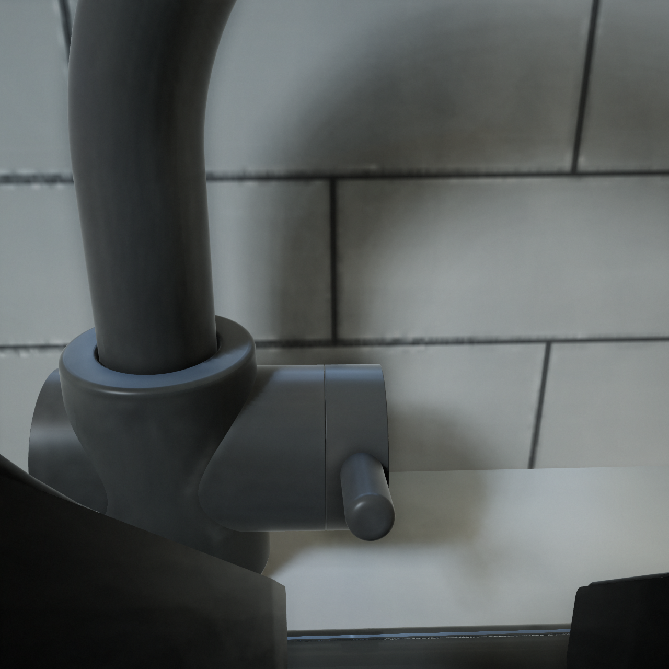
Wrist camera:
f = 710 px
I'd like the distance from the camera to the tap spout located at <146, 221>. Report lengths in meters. Approximately 0.107 meters
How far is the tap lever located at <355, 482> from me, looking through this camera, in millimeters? Approximately 110 millimeters
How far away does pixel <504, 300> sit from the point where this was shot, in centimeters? Approximately 15.7 centimeters
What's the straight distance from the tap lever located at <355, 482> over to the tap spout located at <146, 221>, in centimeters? Approximately 5.1 centimeters
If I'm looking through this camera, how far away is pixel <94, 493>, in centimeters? Approximately 12.2 centimeters
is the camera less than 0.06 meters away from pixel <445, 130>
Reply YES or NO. NO
